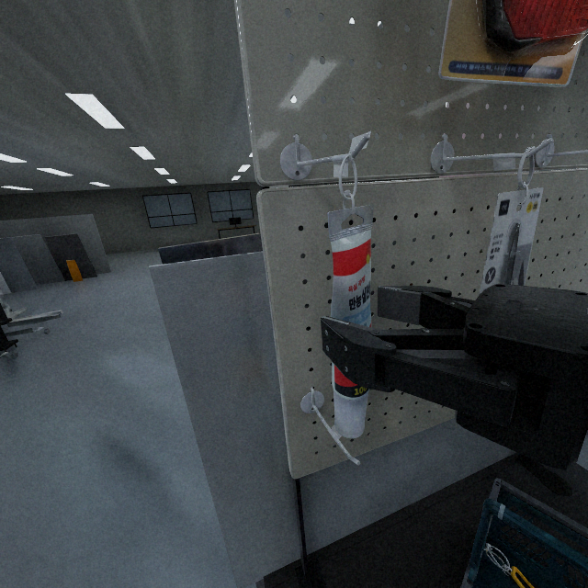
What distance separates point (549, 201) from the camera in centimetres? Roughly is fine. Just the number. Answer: 36
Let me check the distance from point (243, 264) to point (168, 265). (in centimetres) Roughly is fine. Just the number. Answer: 8
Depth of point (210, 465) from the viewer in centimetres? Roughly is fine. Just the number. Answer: 35
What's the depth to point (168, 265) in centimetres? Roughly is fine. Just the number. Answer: 26
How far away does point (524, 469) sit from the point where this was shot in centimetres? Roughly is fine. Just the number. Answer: 61
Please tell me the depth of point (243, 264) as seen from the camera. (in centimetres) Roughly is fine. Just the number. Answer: 28
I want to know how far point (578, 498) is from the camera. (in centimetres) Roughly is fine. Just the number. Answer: 54
